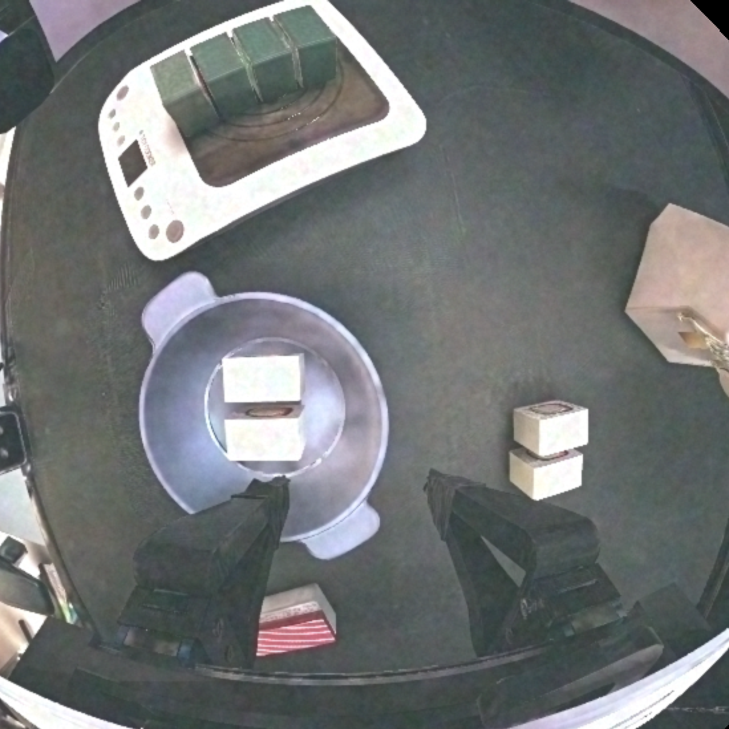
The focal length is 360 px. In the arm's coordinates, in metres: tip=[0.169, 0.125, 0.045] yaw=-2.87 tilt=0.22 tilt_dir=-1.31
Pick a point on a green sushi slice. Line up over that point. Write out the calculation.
Green sushi slice: at (264, 45)
Where the gripper would land: (351, 447)
Offset right in the image ~ -0.038 m
Offset up in the image ~ 0.209 m
Image right, in the arm's axes = (cos(yaw), sin(yaw)) = (cos(-2.87), sin(-2.87)) = (-0.963, -0.268)
Image up, in the arm's axes = (-sin(yaw), cos(yaw)) = (0.268, -0.963)
Move = offset right * image right + offset up * image up = -0.038 * (-0.963, -0.268) + 0.209 * (0.268, -0.963) = (0.093, -0.191) m
New position = tip + move = (0.169, 0.125) + (0.093, -0.191) = (0.262, -0.066) m
Distance to move = sqrt(0.093**2 + (-0.191)**2) = 0.212 m
Lined up already (within 0.02 m)? 0.212 >= 0.02, so no
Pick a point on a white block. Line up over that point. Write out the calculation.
White block: at (553, 424)
Where the gripper would land: (351, 447)
Offset right in the image ~ 0.114 m
Offset up in the image ~ 0.013 m
Image right, in the arm's axes = (cos(yaw), sin(yaw)) = (cos(-2.87), sin(-2.87)) = (-0.963, -0.268)
Image up, in the arm's axes = (-sin(yaw), cos(yaw)) = (0.268, -0.963)
Move = offset right * image right + offset up * image up = 0.114 * (-0.963, -0.268) + 0.013 * (0.268, -0.963) = (-0.106, -0.043) m
New position = tip + move = (0.169, 0.125) + (-0.106, -0.043) = (0.063, 0.082) m
Distance to move = sqrt((-0.106)**2 + (-0.043)**2) = 0.114 m
Lined up already (within 0.02 m)? 0.114 >= 0.02, so no
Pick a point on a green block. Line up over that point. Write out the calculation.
Green block: at (191, 92)
Where the gripper would land: (351, 447)
Offset right in the image ~ -0.073 m
Offset up in the image ~ 0.183 m
Image right, in the arm's axes = (cos(yaw), sin(yaw)) = (cos(-2.87), sin(-2.87)) = (-0.963, -0.268)
Image up, in the arm's axes = (-sin(yaw), cos(yaw)) = (0.268, -0.963)
Move = offset right * image right + offset up * image up = -0.073 * (-0.963, -0.268) + 0.183 * (0.268, -0.963) = (0.119, -0.157) m
New position = tip + move = (0.169, 0.125) + (0.119, -0.157) = (0.288, -0.032) m
Distance to move = sqrt(0.119**2 + (-0.157)**2) = 0.197 m
Lined up already (within 0.02 m)? 0.197 >= 0.02, so no
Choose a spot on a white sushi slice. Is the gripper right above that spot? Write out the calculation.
White sushi slice: at (255, 438)
Where the gripper would land: (351, 447)
Offset right in the image ~ -0.047 m
Offset up in the image ~ 0.013 m
Image right, in the arm's axes = (cos(yaw), sin(yaw)) = (cos(-2.87), sin(-2.87)) = (-0.963, -0.268)
Image up, in the arm's axes = (-sin(yaw), cos(yaw)) = (0.268, -0.963)
Move = offset right * image right + offset up * image up = -0.047 * (-0.963, -0.268) + 0.013 * (0.268, -0.963) = (0.049, 0.000) m
New position = tip + move = (0.169, 0.125) + (0.049, 0.000) = (0.218, 0.125) m
Distance to move = sqrt(0.049**2 + 0.000**2) = 0.049 m
Lined up (within 0.02 m)? 0.049 >= 0.02, so no
